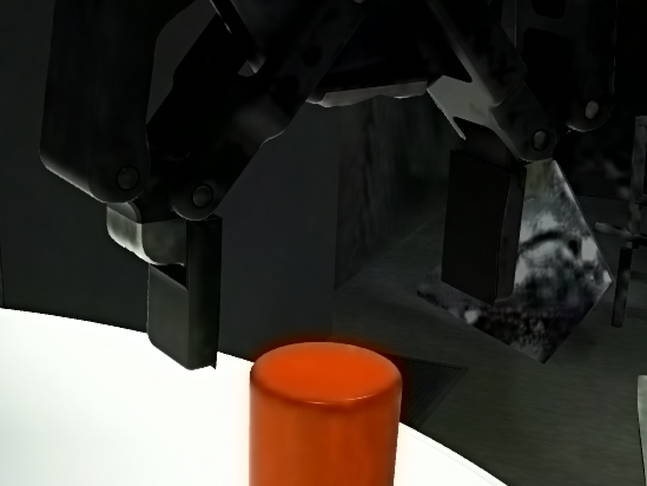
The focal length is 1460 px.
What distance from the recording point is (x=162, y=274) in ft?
1.108

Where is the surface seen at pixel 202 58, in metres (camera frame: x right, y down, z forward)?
(-0.028, -0.043, 0.336)

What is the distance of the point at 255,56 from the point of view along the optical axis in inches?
13.10

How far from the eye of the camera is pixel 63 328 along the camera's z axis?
88.8 centimetres

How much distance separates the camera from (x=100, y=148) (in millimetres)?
300

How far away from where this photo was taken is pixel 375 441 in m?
0.374

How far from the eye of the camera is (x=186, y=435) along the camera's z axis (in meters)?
0.761

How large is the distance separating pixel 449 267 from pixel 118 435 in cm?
39.7

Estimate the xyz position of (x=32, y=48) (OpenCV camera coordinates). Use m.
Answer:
(-0.450, -0.299, 2.240)

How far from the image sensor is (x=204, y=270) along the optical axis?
0.327 m

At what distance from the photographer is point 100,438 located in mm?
754

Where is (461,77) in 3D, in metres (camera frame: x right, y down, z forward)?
(0.034, -0.041, 0.362)

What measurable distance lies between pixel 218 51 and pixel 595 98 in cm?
10.4

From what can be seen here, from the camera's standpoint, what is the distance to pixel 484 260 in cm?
38.6
